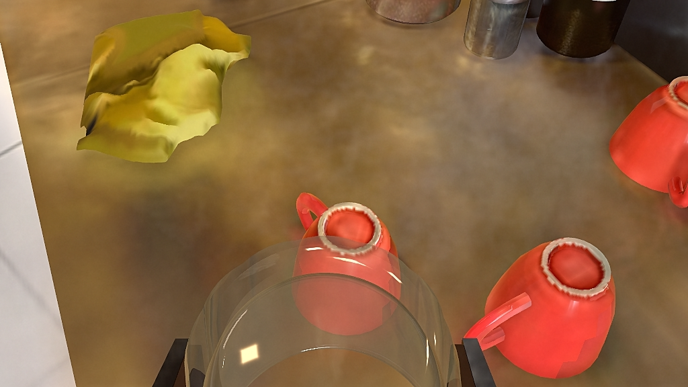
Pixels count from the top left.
Query: i need the depth for the yellow cloth at (143, 74)
(in cm) Number only.
Result: 41.5
Query: i need the depth for the red cup at (543, 314)
(in cm) Number only.
Result: 27.9
Query: i need the depth for the spot at pixel (645, 143)
(in cm) Number only.
Result: 37.2
Query: i need the depth for the spot at pixel (494, 343)
(in cm) Number only.
Result: 30.4
Query: i need the depth for the spot at pixel (127, 91)
(in cm) Number only.
Result: 40.1
Query: i need the depth for the small shaker at (484, 40)
(in cm) Number only.
Result: 45.9
